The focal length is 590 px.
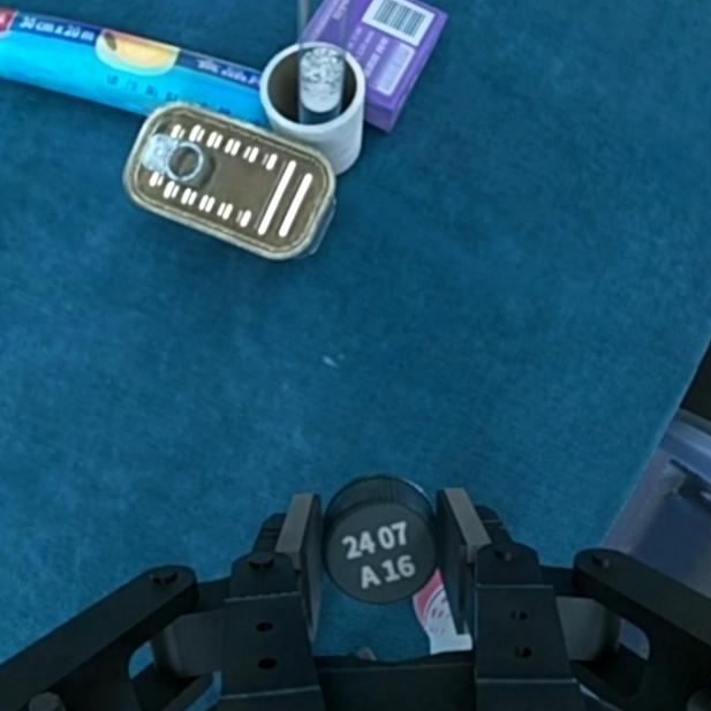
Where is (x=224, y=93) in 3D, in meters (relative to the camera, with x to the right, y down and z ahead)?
(-0.071, -0.145, 0.298)

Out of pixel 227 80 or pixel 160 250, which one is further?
pixel 160 250

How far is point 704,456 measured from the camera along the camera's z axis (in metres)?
0.709

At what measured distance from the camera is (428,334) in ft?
1.177

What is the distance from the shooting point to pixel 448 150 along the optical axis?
0.344 metres

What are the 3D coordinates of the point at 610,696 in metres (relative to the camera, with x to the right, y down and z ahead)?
(0.047, 0.061, 0.087)

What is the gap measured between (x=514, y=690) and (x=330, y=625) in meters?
0.365

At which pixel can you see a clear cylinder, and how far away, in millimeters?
(320, 10), 190 millimeters

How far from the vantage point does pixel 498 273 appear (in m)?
0.354

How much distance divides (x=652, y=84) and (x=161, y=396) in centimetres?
38.6

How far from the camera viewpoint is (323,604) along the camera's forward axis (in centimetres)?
38.2

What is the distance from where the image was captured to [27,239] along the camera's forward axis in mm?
350

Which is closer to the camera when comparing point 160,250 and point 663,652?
point 663,652

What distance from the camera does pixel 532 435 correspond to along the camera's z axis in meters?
0.367

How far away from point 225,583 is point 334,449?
10.29 inches

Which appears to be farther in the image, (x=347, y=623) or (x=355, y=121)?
(x=347, y=623)

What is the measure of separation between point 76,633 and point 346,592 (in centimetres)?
7.5

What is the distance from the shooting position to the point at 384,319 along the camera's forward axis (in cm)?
35.8
